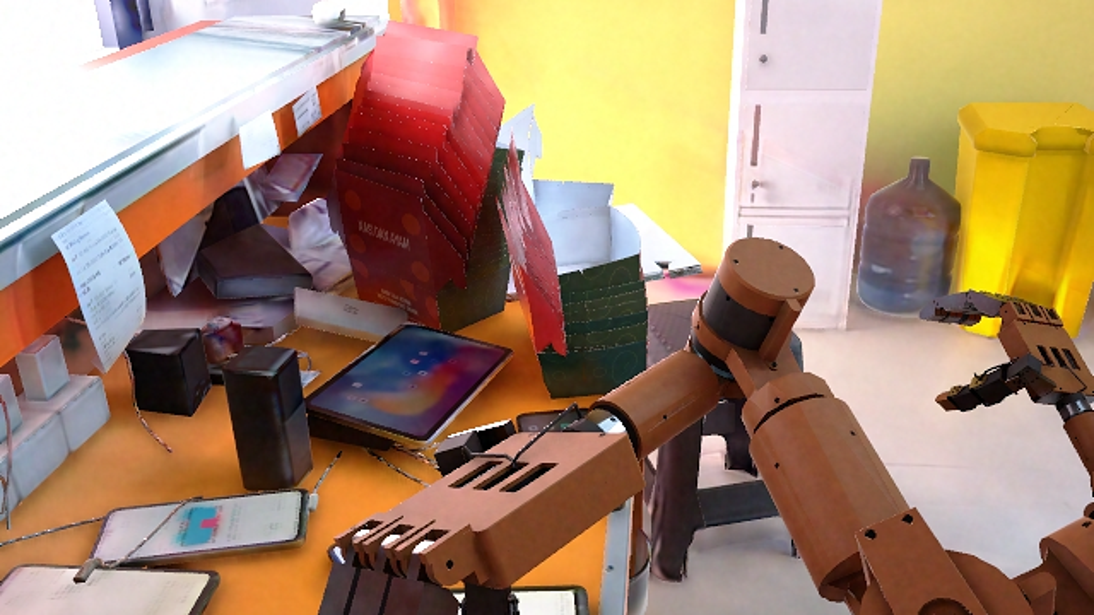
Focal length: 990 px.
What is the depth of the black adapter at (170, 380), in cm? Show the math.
Physical span: about 9.5 cm
Opposite edges: (161, 330), (177, 414)
Apparent span = sqrt((177 - 161)^2 + (414 - 330)^2) = 86 px
Distance from the camera = focal length * physical span / apparent span = 990 * 9.5 / 86 = 109.4 cm
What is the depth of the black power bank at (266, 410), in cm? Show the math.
Physical span: about 13.8 cm
Opposite edges: (257, 345), (278, 490)
Apparent span = sqrt((278 - 257)^2 + (490 - 345)^2) = 147 px
Distance from the camera = focal length * physical span / apparent span = 990 * 13.8 / 147 = 92.9 cm
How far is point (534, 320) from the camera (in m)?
1.035
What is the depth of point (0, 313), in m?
0.630
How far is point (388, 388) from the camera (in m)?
1.029
